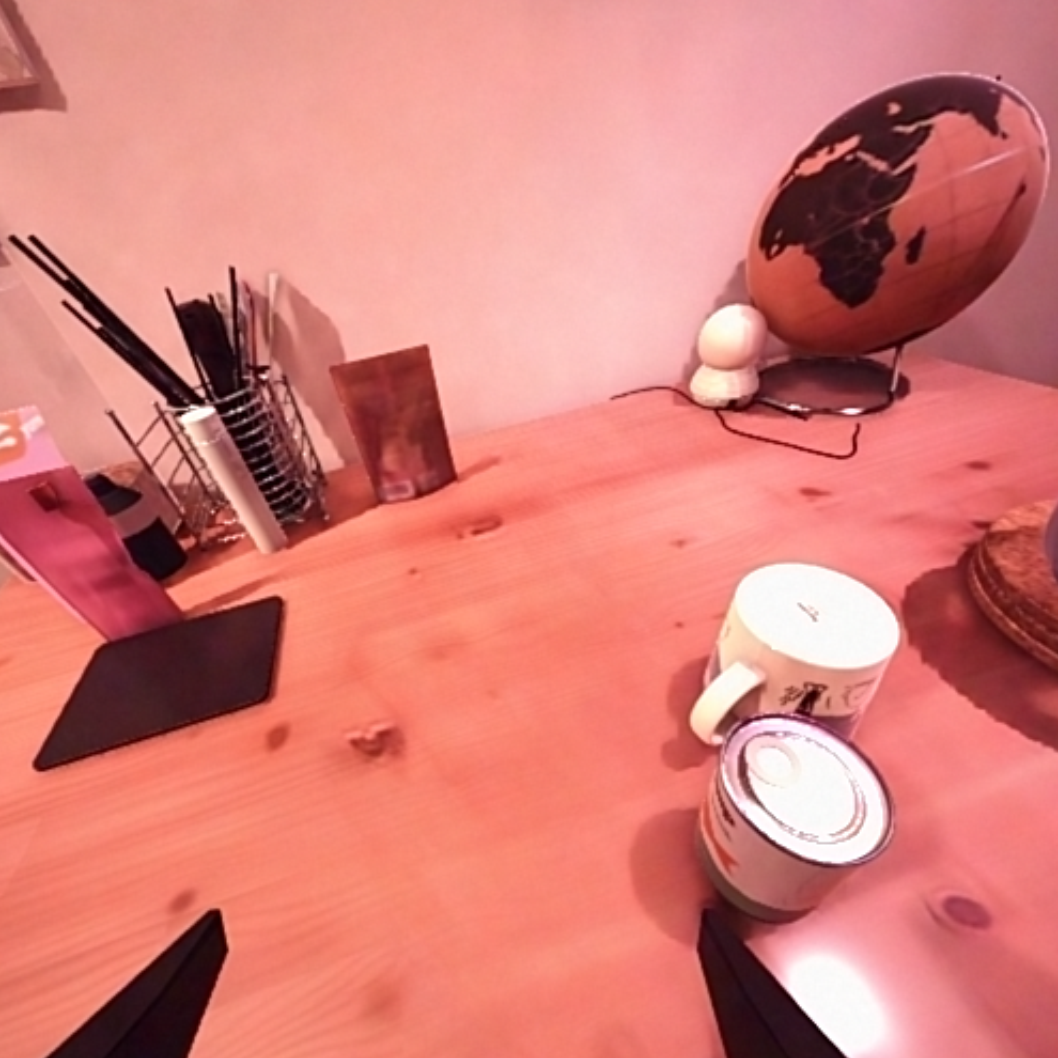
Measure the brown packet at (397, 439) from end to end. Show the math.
Physical size ≈ 15.5 cm
Opposite edges: (378, 355), (412, 500)
Size in the image = √((412 − 378)² + (500 − 355)²) = 149 px
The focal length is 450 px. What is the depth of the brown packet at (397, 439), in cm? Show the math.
Distance = focal length × physical size ÷ size in the image = 450 × 15.5 ÷ 149 = 46.8 cm
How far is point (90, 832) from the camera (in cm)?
27.6
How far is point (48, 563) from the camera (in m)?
0.35
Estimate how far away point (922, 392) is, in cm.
55.5
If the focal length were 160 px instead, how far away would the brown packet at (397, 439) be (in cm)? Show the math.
Distance = focal length × physical size ÷ size in the image = 160 × 15.5 ÷ 149 = 16.6 cm
